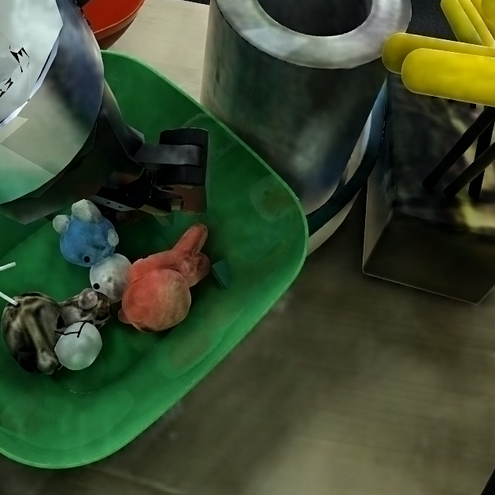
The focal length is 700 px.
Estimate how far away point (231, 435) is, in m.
0.398
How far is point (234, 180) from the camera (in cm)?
41.2
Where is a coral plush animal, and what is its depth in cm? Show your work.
Pixel: (168, 283)
Endpoints: (138, 329), (191, 225)
Span in pixels = sqrt((191 - 138)**2 + (329 - 225)**2) = 117 px
Actual span ~ 6.8 cm
Distance = focal length * actual span / span in pixels = 700 * 6.8 / 117 = 40.7 cm
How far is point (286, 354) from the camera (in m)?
0.426
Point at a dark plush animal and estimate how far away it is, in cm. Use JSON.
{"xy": [42, 349], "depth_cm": 37.2}
